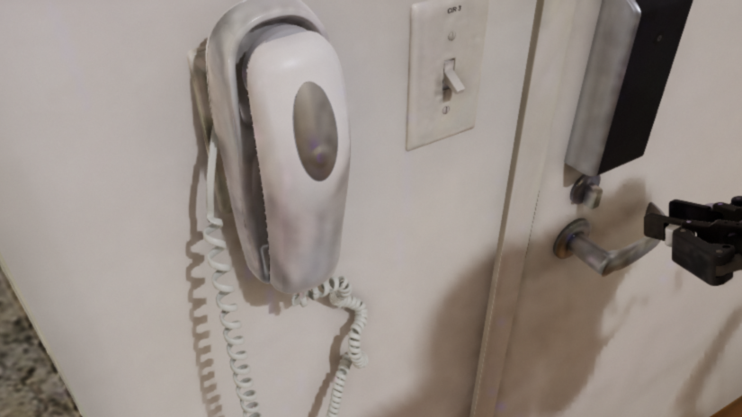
Along the camera's viewing axis, the white coiled telephone cable at (357, 358) is 0.603 metres out.
The width across the white telephone handset at (281, 76) works out to 0.053 metres.
From the lens, the light switch at (443, 116) is about 0.528 metres away.
